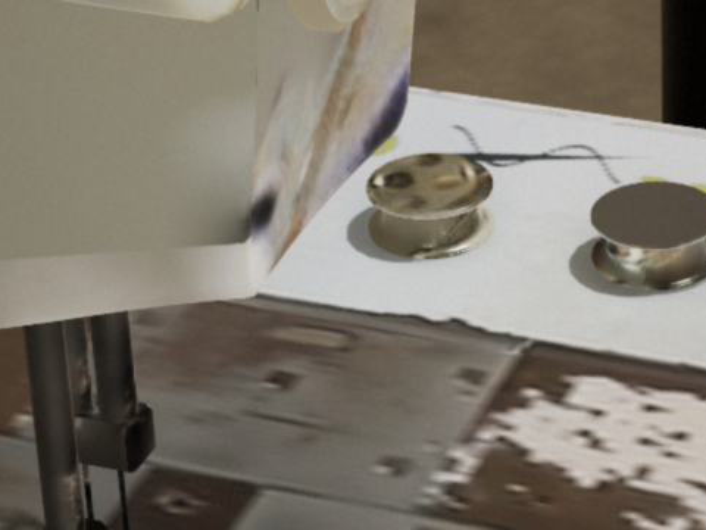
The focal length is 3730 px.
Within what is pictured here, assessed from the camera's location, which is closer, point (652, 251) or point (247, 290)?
point (247, 290)

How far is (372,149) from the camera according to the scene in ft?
1.874

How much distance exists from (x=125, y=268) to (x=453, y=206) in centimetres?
17.5

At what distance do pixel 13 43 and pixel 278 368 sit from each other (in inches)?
6.50

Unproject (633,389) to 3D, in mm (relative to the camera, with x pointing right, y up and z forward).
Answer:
(50, -22, 663)

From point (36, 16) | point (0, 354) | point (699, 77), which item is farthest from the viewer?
point (699, 77)

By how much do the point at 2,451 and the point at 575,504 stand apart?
0.336 ft

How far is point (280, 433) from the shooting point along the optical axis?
0.657 metres

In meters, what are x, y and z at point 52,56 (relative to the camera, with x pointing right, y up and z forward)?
(-0.042, 0.029, 0.520)

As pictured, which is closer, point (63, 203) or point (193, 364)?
point (63, 203)

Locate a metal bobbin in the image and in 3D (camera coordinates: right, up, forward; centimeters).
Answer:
[674,243], at (5.9, 0.4, 68.7)

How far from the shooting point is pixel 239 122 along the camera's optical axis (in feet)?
1.687

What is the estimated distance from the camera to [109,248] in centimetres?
53.6

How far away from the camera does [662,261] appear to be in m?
0.691

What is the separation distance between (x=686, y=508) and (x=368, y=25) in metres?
0.121

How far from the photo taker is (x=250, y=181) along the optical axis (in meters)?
0.522

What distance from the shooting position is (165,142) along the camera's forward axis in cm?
52.0

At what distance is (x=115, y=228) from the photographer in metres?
0.533
